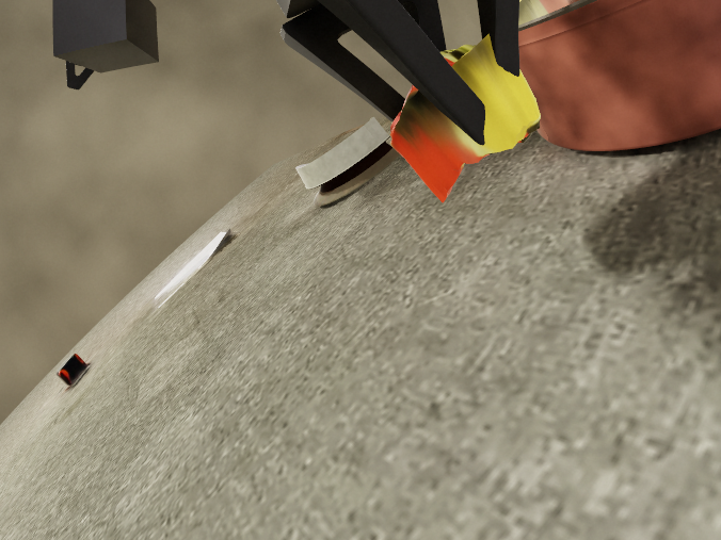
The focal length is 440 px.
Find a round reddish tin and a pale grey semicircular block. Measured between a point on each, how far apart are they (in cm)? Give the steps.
Round reddish tin: at (682, 82), depth ≈ 14.0 cm
Pale grey semicircular block: at (365, 154), depth ≈ 43.3 cm
Offset in the image plane ≈ 12.4 cm
Depth offset = 43.3 - 14.0 = 29.3 cm
Total distance = √(offset in the image plane² + depth offset²) = √(12.4² + 29.3²) = 31.8 cm
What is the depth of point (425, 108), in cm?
12.8
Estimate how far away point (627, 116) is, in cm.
17.0
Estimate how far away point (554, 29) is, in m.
0.170
